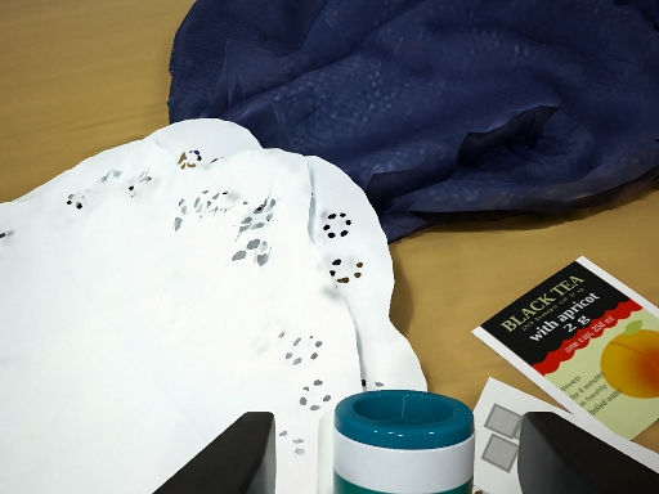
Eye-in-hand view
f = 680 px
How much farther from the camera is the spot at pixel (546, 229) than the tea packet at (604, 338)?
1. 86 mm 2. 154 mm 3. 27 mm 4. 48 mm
4

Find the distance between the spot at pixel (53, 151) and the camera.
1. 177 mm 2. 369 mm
2

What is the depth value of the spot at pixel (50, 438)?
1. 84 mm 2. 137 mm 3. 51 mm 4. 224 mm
4

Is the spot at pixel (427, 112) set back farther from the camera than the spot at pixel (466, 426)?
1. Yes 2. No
1

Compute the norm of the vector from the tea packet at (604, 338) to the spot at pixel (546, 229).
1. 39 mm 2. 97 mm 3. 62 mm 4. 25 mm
3

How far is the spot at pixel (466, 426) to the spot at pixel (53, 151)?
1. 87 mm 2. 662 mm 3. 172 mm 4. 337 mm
4

